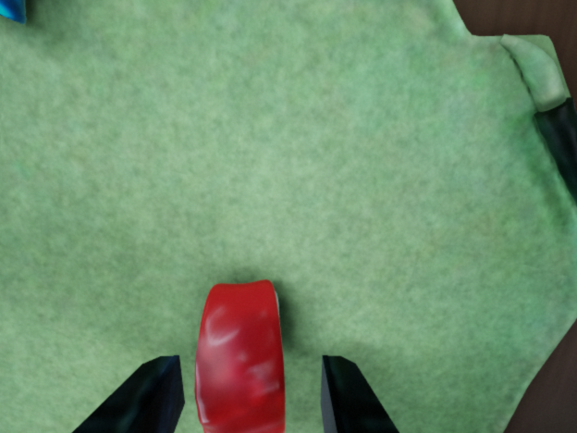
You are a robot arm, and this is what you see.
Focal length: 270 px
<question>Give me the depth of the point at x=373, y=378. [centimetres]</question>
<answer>12.2 cm</answer>
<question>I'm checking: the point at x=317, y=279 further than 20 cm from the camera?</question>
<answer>No</answer>
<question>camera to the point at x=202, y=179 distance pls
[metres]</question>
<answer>0.098 m</answer>
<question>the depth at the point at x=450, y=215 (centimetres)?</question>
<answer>10.3 cm</answer>
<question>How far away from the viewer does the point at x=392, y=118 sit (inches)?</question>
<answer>3.7 in</answer>
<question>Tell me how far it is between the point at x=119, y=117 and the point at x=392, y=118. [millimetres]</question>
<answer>94 mm</answer>
